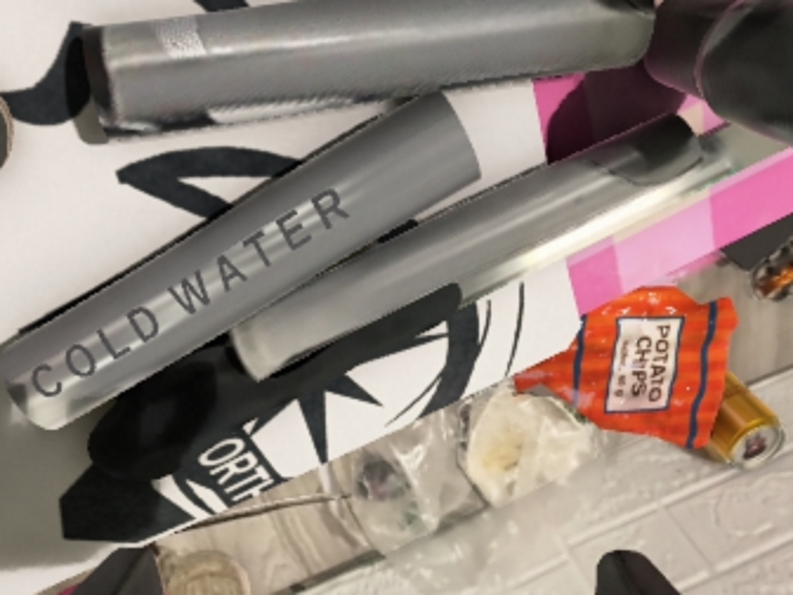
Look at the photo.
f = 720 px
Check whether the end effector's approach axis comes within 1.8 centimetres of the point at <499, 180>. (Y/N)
N.
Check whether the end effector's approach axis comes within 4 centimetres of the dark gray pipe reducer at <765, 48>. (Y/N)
N.
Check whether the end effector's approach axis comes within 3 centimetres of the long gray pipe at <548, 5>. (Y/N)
N.
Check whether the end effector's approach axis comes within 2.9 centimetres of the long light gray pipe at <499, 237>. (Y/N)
N.
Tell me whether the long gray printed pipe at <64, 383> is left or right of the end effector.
Left.
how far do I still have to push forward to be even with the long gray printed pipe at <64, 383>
9.7 centimetres.
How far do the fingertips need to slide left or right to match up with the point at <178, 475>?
Left 7.4 centimetres.
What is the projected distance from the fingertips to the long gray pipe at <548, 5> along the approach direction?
13.6 centimetres.
